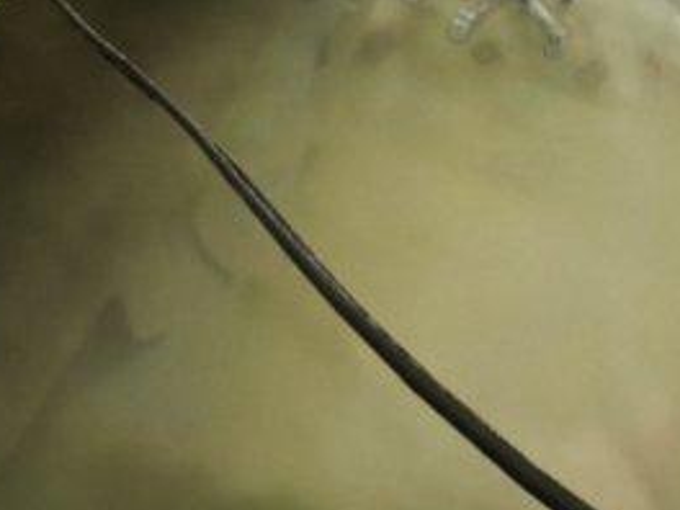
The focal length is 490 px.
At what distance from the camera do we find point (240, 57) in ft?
4.078

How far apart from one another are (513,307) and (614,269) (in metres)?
0.298

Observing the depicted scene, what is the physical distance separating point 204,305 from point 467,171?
66.0 centimetres

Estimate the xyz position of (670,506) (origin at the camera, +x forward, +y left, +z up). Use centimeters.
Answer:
(87.7, -59.4, -43.4)

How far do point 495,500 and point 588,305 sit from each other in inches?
17.35

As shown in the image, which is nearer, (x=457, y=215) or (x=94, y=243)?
(x=94, y=243)

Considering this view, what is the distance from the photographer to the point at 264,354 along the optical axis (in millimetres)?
925

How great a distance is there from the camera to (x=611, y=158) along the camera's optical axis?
4.103ft

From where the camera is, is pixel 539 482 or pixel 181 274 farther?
pixel 181 274

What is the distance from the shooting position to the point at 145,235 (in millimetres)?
998

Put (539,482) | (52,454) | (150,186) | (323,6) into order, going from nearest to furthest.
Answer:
(539,482)
(52,454)
(150,186)
(323,6)

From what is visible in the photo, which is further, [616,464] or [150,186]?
[150,186]

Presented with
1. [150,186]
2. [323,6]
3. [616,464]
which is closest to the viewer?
[616,464]

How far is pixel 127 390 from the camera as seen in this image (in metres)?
0.881

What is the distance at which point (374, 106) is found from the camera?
1.224m

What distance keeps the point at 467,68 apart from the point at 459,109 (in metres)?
0.189

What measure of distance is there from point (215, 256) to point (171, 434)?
0.981 ft

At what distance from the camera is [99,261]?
96.7 centimetres

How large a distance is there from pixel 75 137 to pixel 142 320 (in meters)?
0.438

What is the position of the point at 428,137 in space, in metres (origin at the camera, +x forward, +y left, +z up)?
(1.199, -0.236, 0.309)

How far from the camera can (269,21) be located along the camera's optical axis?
52.06 inches

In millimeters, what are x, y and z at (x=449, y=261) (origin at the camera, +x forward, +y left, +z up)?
(1045, -245, -5)

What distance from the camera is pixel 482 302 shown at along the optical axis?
1011 millimetres
